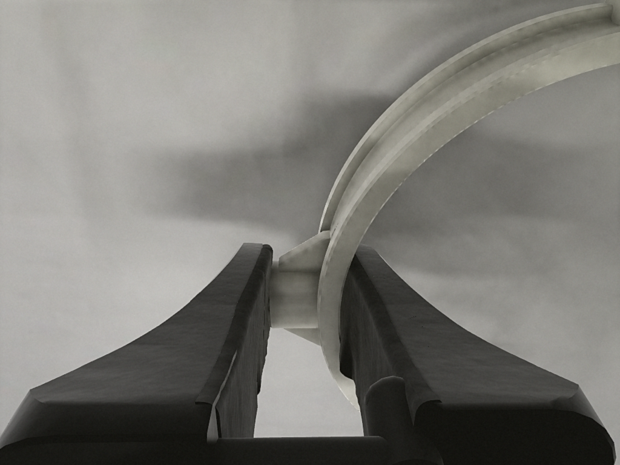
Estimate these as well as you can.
Q1. Depth estimate for the white pipe clamp @ (502,72), please.
A1. 8.0 centimeters

Q2. The surface at (424,258) is how far from the camera?
A2. 15.5 centimeters

Q3. Can you tell how far the surface at (196,105) is from the camera?
A3. 12.7 centimeters

